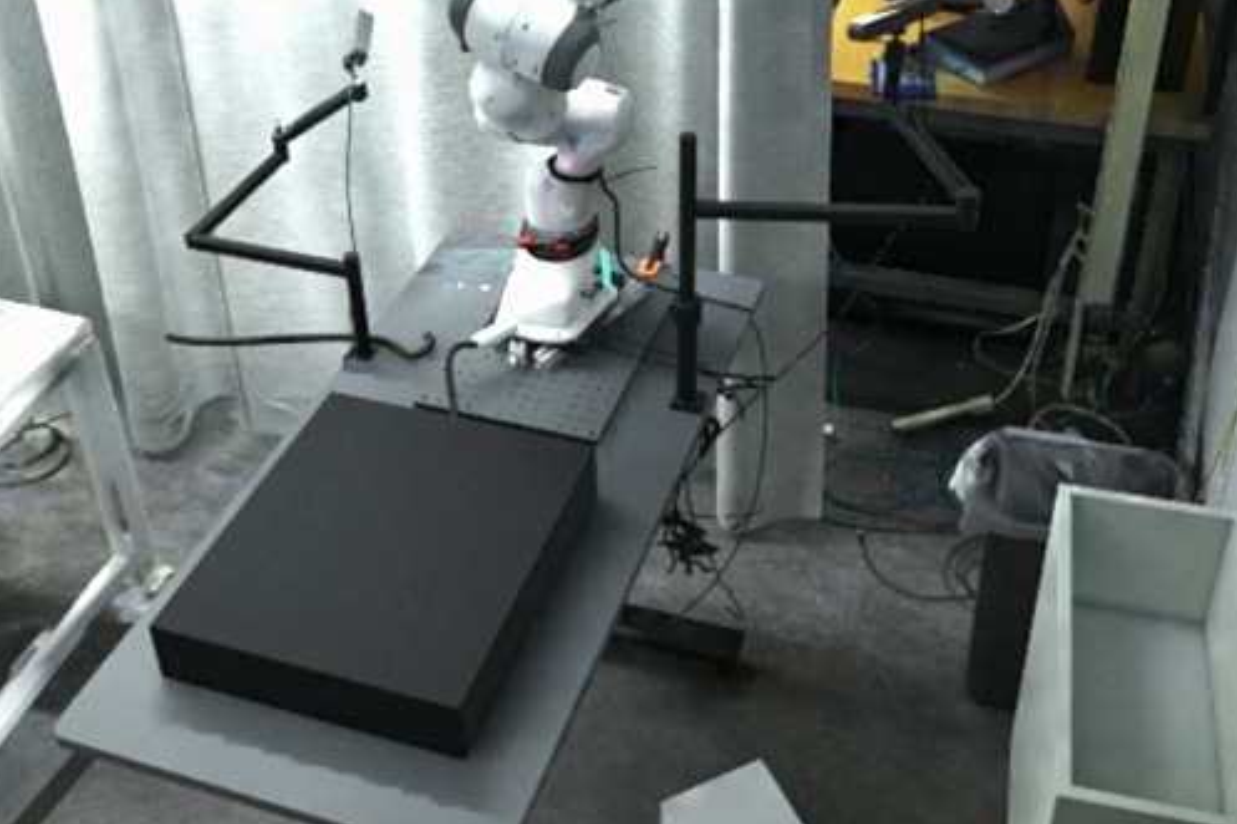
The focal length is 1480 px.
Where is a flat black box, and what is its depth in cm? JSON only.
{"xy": [429, 553], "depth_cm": 192.6}
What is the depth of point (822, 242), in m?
2.946
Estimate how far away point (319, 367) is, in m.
3.518
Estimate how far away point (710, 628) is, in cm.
298.6
